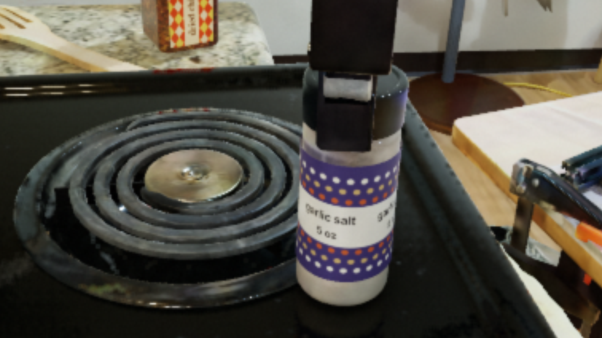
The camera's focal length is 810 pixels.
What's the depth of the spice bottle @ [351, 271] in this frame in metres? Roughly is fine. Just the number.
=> 0.37
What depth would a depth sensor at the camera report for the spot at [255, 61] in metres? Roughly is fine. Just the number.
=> 0.73
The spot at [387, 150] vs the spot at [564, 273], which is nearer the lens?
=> spot at [387, 150]
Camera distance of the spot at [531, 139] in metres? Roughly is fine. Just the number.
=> 0.86
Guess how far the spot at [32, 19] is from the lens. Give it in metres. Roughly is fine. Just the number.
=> 0.76
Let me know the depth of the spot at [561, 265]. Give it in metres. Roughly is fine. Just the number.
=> 0.75
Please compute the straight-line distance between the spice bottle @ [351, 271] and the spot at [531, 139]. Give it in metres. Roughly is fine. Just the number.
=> 0.55
